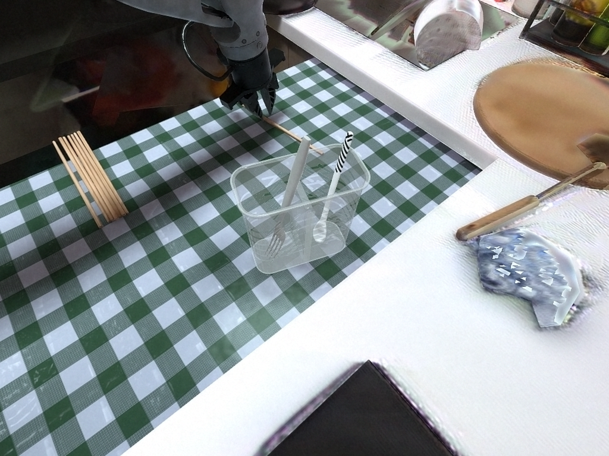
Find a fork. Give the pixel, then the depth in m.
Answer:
(306,140), 0.359 m

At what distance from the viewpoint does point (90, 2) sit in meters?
0.793

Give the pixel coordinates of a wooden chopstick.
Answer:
(85, 143)

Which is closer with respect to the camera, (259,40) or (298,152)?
(298,152)

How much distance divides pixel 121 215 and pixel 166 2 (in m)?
0.318

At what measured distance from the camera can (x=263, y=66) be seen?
0.533 m

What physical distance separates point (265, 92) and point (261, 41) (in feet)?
0.416

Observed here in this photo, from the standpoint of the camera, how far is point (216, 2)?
1.369ft

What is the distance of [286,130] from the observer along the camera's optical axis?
654mm

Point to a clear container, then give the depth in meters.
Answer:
(305,248), 0.459 meters

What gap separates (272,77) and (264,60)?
61 millimetres

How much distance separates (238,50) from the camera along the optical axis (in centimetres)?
48.7

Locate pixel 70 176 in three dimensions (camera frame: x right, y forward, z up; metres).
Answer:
(-0.405, 0.576, 0.090)

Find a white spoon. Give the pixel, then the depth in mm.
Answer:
(341, 160), 424 mm

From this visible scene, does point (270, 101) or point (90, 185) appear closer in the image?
point (90, 185)

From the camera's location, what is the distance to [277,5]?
0.778 m

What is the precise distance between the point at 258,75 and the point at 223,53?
0.202 feet

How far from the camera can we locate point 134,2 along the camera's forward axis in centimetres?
34.7

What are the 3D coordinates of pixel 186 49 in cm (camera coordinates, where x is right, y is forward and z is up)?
(-18.7, 52.8, 28.4)

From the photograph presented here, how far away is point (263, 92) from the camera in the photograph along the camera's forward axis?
24.59 inches

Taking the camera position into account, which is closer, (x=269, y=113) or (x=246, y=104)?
(x=246, y=104)
